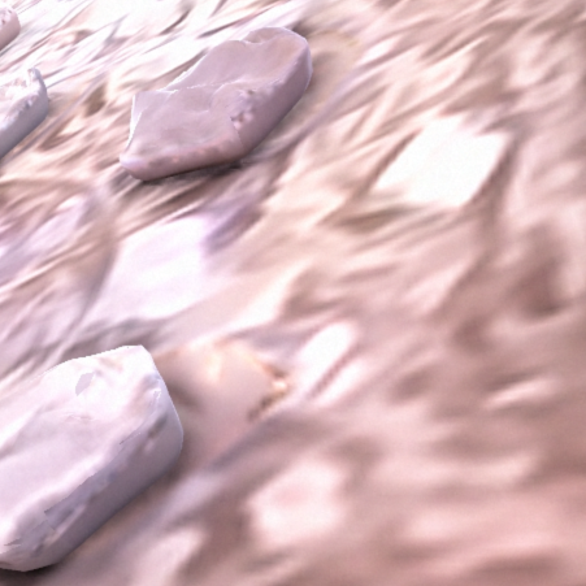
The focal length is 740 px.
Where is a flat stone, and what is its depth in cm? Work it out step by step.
Location: (269, 85)
Edge pixels: (122, 166), (310, 52)
Size in pixels = sqrt((310 - 122)^2 + (166 - 52)^2) = 220 px
Actual size ≈ 8.4 cm
Depth = focal length * actual size / size in pixels = 740 * 8.4 / 220 = 28.3 cm
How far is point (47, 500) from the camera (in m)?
0.158
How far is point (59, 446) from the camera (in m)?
0.164
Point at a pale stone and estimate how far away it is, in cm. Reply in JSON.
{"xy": [16, 519], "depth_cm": 15.7}
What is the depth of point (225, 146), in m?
0.266
